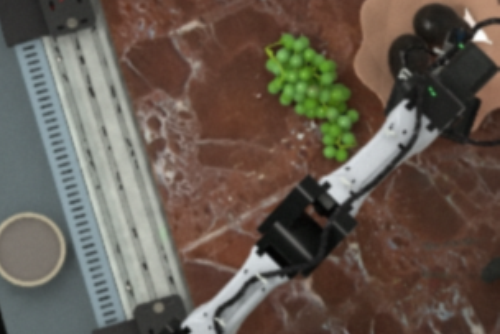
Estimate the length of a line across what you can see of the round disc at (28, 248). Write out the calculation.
Real size ~ 10.3 cm
Edge pixels: (28, 212), (28, 285)
Size in the image = 285 - 212 = 73 px
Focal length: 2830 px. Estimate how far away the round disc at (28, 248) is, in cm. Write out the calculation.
Depth = focal length * real size / size in the image = 2830 * 10.3 / 73 = 399.3 cm
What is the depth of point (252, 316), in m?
3.98
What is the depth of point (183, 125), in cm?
403.2
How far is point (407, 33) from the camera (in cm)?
400.8
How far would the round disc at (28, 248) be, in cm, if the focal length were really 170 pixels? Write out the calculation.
Depth = focal length * real size / size in the image = 170 * 10.3 / 73 = 24.0 cm
